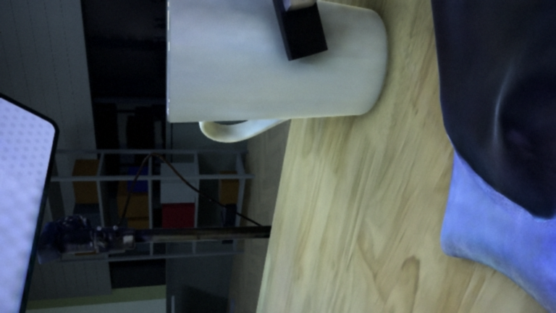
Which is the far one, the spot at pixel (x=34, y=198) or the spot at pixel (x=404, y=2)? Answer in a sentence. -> Looking at the spot at pixel (x=34, y=198) and the spot at pixel (x=404, y=2), the one further back is the spot at pixel (x=34, y=198).
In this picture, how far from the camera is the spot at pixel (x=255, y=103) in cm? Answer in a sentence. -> The camera sees the spot at pixel (x=255, y=103) at a depth of 24.7 centimetres.
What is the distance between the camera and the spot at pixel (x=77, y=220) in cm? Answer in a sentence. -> The spot at pixel (x=77, y=220) lies at roughly 59.1 centimetres from the camera.
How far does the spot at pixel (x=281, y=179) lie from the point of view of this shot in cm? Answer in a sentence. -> In camera coordinates, the spot at pixel (x=281, y=179) has a depth of 49.7 centimetres.
